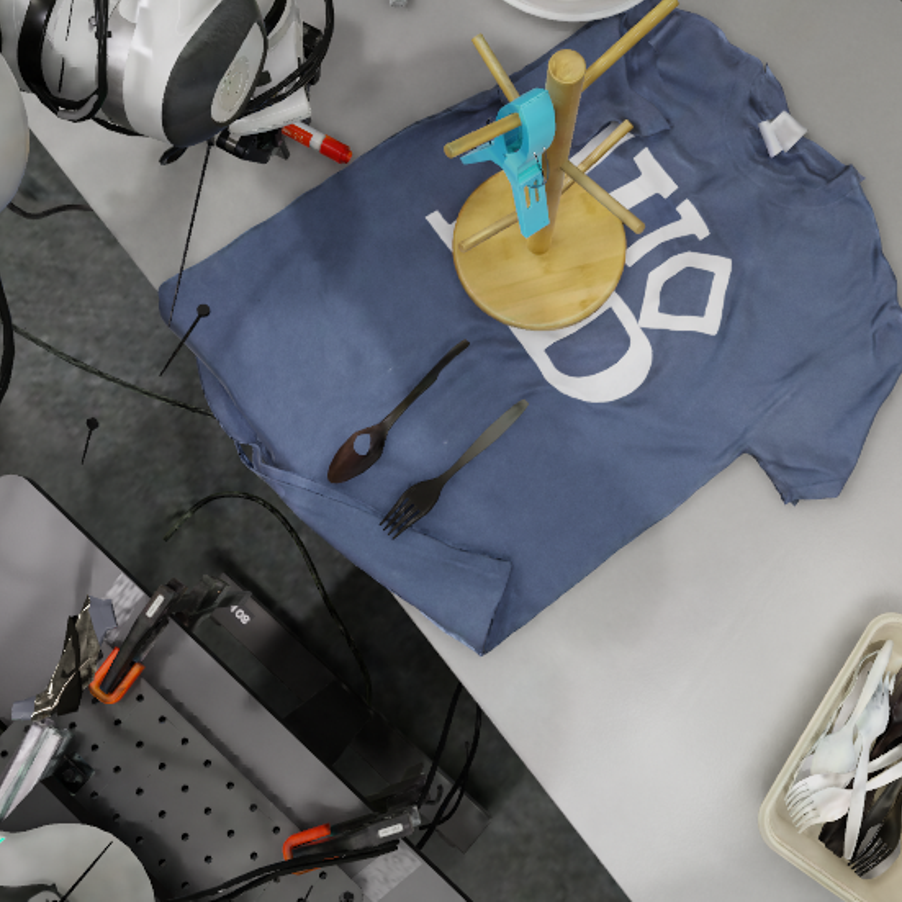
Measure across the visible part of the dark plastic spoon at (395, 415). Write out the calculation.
Actual span ≈ 18.0 cm
Endpoints: (330, 481), (469, 342)
Span in pixels = √((469 - 330)² + (481 - 342)²) = 197 px
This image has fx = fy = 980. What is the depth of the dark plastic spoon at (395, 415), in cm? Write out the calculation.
Depth = focal length · actual span / span in pixels = 980 · 18.0 / 197 = 89.5 cm
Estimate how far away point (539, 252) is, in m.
0.912
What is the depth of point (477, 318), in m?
0.914
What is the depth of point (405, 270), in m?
0.926
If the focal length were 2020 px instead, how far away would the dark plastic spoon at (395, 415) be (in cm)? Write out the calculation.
Depth = focal length · actual span / span in pixels = 2020 · 18.0 / 197 = 184.6 cm
